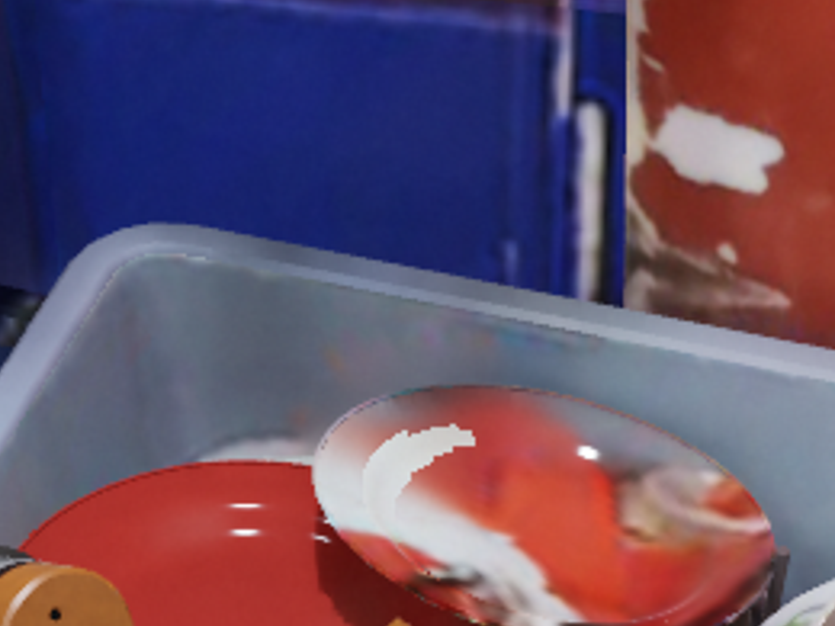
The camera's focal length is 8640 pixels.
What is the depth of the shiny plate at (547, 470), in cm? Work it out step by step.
Real span: about 17.8 cm
Edge pixels: (315, 458), (773, 572)
Span in pixels = sqrt((773 - 315)^2 + (572 - 458)^2) = 472 px
Distance = focal length * real span / span in pixels = 8640 * 17.8 / 472 = 325.8 cm
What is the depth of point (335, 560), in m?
3.280
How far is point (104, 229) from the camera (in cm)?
377.5
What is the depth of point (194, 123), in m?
3.737
